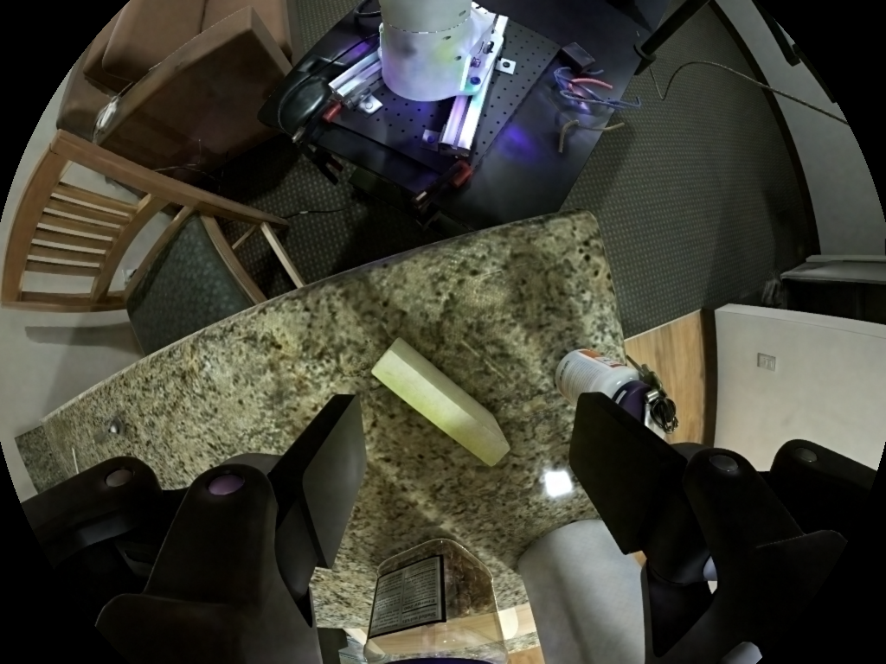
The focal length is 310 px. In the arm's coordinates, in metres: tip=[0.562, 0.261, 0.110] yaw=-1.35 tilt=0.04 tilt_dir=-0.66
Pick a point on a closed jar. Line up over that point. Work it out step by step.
Closed jar: at (407, 607)
Spot straight below the gripper: (444, 329)
Offset right in the picture: about -0.037 m
Offset up in the picture: about -0.246 m
Picture right, in the arm's axes = (cos(yaw), sin(yaw)) = (cos(-1.35), sin(-1.35)) = (0.219, -0.976)
Picture up, in the arm's axes = (-sin(yaw), cos(yaw)) = (0.976, 0.219)
Move = offset right * picture right + offset up * picture up = -0.037 * (0.219, -0.976) + (-0.246) * (0.976, 0.219) = (-0.248, -0.018) m
Goal = tip + move = (0.562, 0.261) + (-0.248, -0.018) = (0.314, 0.243) m
Distance to move = sqrt((-0.248)^2 + (-0.018)^2) = 0.249 m
Lined up before the move (within 0.02 m)? 0.249 >= 0.02, so no
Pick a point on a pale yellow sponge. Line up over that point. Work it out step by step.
Pale yellow sponge: at (409, 365)
Spot straight below the gripper: (444, 329)
Offset right in the picture: about -0.026 m
Offset up in the picture: about -0.014 m
Picture right, in the arm's axes = (cos(yaw), sin(yaw)) = (cos(-1.35), sin(-1.35)) = (0.219, -0.976)
Picture up, in the arm's axes = (-sin(yaw), cos(yaw)) = (0.976, 0.219)
Move = offset right * picture right + offset up * picture up = -0.026 * (0.219, -0.976) + (-0.014) * (0.976, 0.219) = (-0.019, 0.022) m
Goal = tip + move = (0.562, 0.261) + (-0.019, 0.022) = (0.543, 0.283) m
Distance to move = sqrt((-0.019)^2 + 0.022^2) = 0.029 m
Lined up before the move (within 0.02 m)? 0.029 >= 0.02, so no
